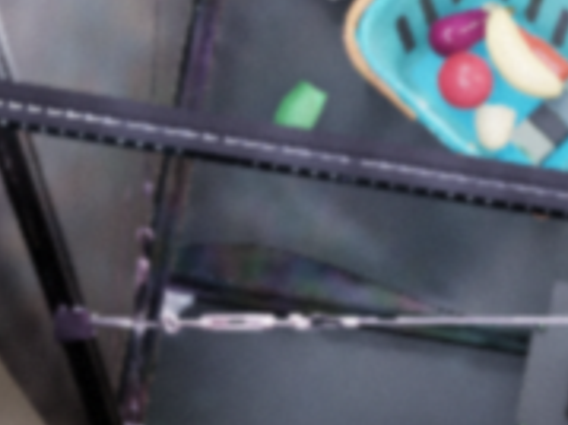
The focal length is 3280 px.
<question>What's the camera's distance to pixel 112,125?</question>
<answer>Roughly 1.58 metres.</answer>
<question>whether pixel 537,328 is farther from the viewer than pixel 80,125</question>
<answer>Yes.</answer>
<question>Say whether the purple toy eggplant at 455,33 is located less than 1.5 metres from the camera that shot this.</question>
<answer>No.</answer>
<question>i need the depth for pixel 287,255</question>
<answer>Roughly 2.89 metres.</answer>
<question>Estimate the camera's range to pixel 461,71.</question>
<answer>Roughly 2.87 metres.</answer>
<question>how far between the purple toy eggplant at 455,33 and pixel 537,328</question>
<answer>Roughly 0.27 metres.</answer>
